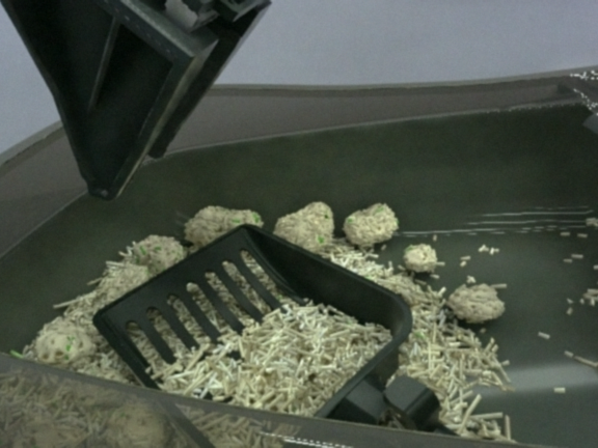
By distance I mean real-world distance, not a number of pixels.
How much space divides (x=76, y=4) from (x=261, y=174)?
190 mm

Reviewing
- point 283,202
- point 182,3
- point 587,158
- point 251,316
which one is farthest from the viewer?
point 283,202

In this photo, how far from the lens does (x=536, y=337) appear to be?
22.5cm

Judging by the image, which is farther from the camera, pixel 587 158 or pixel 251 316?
pixel 587 158

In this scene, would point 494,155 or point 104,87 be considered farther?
point 494,155

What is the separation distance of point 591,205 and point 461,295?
115mm

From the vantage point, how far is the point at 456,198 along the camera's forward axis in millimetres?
311

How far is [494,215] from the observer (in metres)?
0.305

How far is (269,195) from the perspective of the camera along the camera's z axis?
1.105 ft

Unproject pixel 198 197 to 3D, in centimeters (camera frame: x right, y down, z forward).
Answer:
(-6.9, -1.8, 34.4)

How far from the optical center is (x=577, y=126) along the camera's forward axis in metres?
0.283

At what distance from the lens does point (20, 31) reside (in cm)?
14.7

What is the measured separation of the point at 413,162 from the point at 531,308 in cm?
11.1

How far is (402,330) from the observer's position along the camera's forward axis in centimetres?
20.2

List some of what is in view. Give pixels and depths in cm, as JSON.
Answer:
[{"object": "black litter scoop", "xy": [387, 307], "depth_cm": 22.4}]

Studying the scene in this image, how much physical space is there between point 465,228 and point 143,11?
0.231 metres

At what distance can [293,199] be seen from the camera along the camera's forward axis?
0.334 m

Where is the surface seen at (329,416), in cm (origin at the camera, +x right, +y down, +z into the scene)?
(1.0, 6.6, 17.4)
